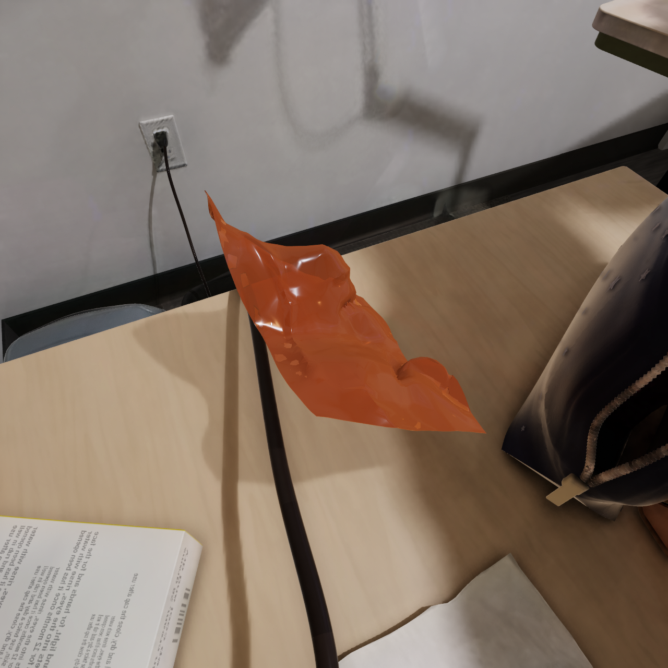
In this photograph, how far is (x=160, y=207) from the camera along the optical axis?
41.19 inches

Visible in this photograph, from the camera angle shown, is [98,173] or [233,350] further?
[98,173]

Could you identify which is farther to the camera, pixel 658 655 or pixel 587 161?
pixel 587 161

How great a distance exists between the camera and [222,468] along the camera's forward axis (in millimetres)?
208

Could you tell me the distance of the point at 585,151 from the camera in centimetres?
160.8

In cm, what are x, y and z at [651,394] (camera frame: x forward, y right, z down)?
(19.3, 14.0, 2.7)

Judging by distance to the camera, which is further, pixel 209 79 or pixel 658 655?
pixel 209 79

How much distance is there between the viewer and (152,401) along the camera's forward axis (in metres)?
0.228

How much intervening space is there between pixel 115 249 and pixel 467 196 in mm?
1117

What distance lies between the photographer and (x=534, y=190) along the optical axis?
5.279 ft

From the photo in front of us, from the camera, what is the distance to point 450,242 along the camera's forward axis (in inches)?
11.99

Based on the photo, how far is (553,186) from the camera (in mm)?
1627

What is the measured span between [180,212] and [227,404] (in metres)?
0.797

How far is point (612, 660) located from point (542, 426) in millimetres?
89

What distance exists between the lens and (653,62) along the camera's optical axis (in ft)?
1.744

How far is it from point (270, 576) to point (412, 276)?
0.619 ft

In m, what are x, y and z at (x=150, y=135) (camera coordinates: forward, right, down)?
(0.909, -0.381, -0.410)
